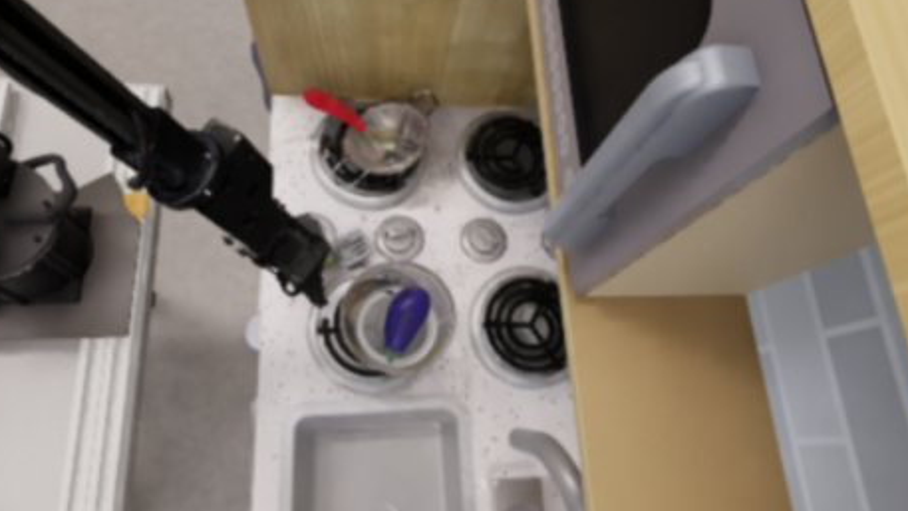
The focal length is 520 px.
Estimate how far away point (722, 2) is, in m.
0.192
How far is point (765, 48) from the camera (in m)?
0.171
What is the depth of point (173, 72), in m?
1.260
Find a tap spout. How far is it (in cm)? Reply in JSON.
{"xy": [561, 458], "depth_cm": 34.5}
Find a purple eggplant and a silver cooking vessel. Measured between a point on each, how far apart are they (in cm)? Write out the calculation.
Purple eggplant: pixel (404, 317), depth ≈ 49.8 cm
Silver cooking vessel: pixel (398, 118), depth ≈ 58.5 cm
Gap in the image plane ≈ 21.7 cm
Depth gap = 58.5 - 49.8 = 8.7 cm
Total distance = sqrt(gap in the image plane^2 + depth gap^2) = sqrt(21.7^2 + 8.7^2) = 23.4 cm
